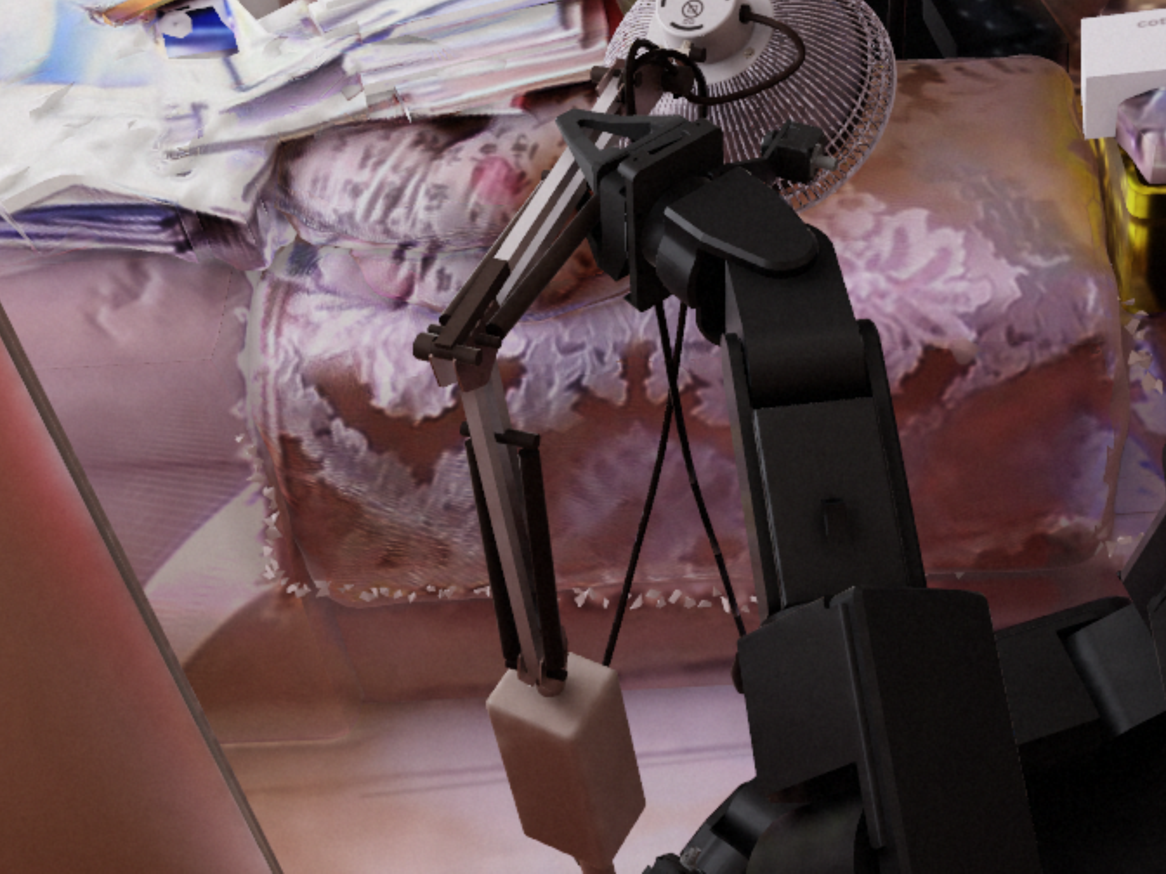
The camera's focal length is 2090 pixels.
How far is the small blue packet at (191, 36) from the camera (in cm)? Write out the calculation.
Physical size ≈ 5.5 cm
Edge pixels: (165, 42), (230, 29)
Apparent size = √((230 - 165)² + (42 - 29)²) = 66 px
Distance = focal length · physical size / apparent size = 2090 · 5.5 / 66 = 174.2 cm
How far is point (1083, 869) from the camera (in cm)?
161.9
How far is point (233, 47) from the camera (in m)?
1.686
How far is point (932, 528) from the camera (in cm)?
178.1
